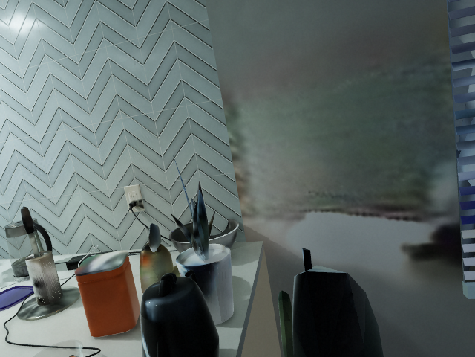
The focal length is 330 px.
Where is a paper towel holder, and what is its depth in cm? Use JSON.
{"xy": [38, 313], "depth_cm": 107.9}
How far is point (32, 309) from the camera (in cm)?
111.0
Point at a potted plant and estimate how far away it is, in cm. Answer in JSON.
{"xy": [211, 259], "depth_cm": 88.5}
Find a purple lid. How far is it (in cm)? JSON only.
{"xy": [0, 303], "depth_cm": 123.2}
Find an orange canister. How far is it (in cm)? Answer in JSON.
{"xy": [95, 285], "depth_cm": 87.9}
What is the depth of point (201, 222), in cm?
87.9
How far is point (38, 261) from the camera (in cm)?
109.3
